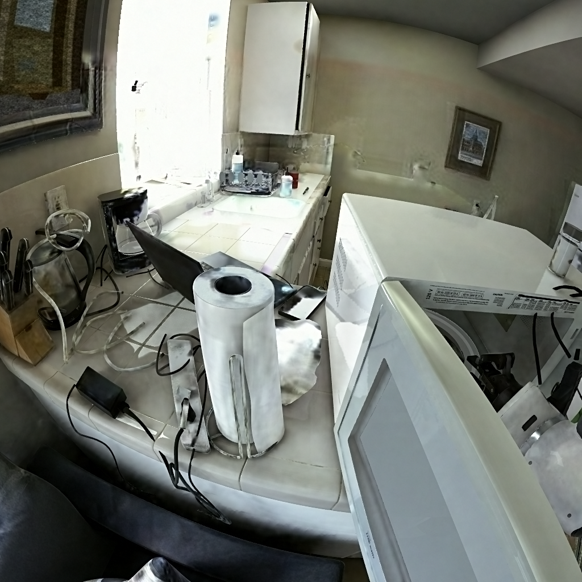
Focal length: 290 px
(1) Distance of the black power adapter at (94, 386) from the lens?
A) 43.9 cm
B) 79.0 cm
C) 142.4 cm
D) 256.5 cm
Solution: A
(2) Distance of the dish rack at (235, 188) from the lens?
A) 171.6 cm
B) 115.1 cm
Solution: A
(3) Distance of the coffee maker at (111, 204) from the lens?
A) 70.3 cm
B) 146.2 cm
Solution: A
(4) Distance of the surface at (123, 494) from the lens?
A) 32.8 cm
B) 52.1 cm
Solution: B
